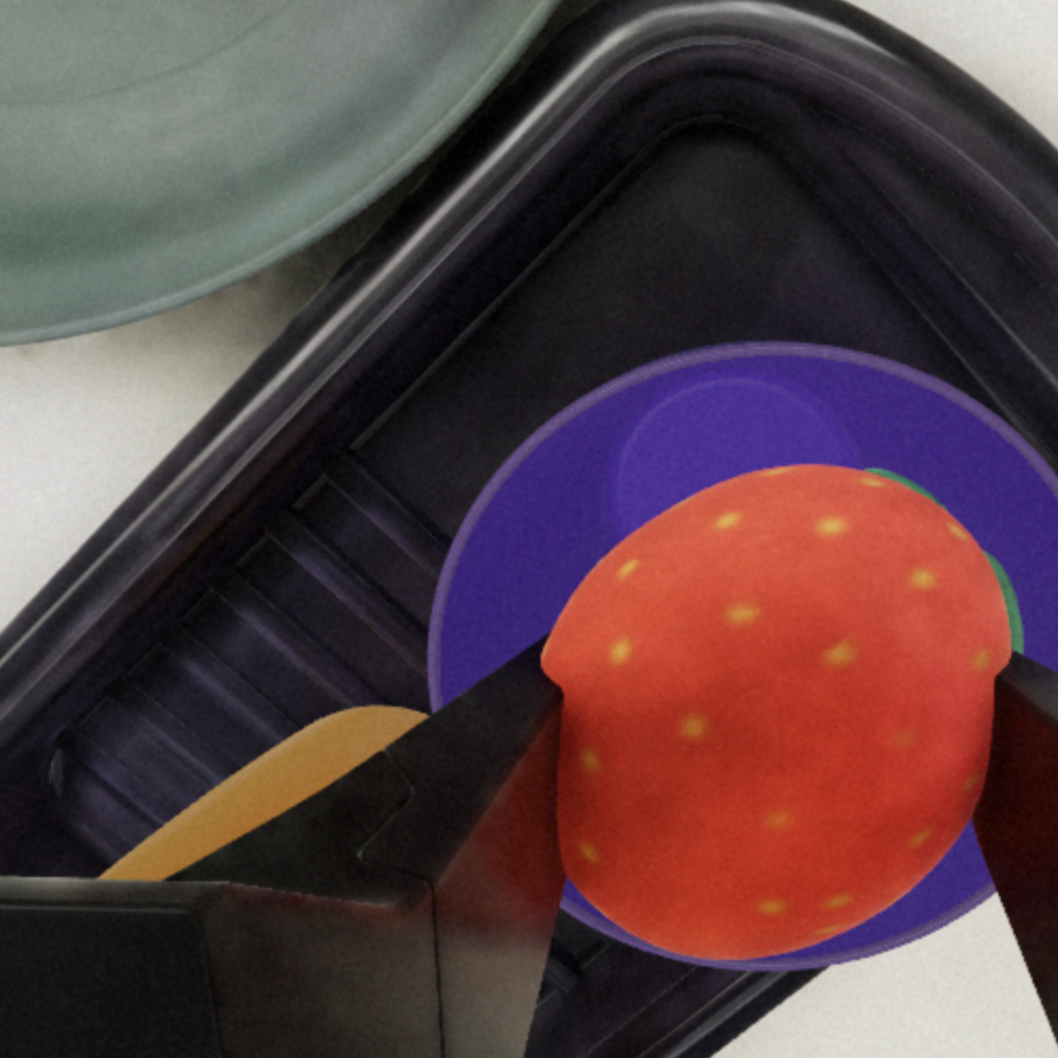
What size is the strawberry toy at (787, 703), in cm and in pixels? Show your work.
True size ~ 4.5 cm
Edges: (764, 468), (811, 944)
Size in pixels = sqrt((811 - 764)**2 + (944 - 468)**2) = 478 px
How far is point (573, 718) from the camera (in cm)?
8.6
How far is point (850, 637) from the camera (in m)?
0.084
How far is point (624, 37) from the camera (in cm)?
14.4
